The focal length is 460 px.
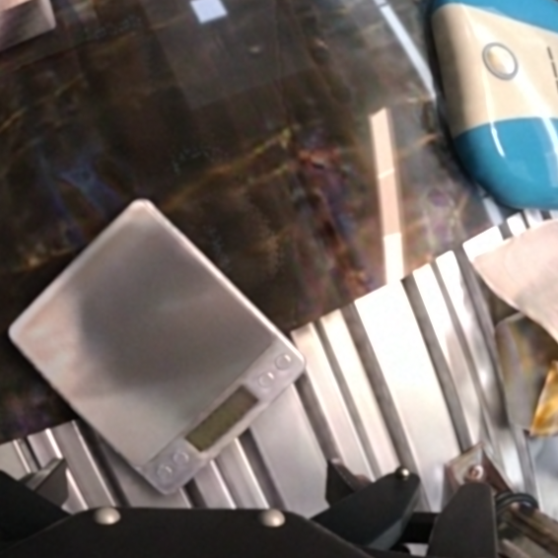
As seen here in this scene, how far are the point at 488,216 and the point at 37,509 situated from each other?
10.95 inches

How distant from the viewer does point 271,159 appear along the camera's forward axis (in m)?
0.249

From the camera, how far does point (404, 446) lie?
0.268 meters

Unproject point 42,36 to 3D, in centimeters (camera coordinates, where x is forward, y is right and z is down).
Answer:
(23.0, -14.4, -15.1)

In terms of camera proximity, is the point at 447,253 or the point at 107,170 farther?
the point at 447,253

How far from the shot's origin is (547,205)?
10.38 inches

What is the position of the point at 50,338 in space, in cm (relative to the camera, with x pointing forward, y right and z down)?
(20.9, -11.3, 3.2)

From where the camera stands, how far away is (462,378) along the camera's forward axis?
26.4 centimetres

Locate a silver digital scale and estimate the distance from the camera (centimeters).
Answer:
(186, 388), 22.0 centimeters

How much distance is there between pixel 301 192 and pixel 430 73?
0.408 feet

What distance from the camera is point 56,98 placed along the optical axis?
9.09 inches

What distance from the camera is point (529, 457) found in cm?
27.2

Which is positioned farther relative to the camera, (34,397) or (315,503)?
(315,503)

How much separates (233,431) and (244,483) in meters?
0.038

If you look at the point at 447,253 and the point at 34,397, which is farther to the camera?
the point at 447,253

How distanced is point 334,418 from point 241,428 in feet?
0.179

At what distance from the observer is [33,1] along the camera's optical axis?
0.643 ft

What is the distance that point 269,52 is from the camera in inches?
9.95
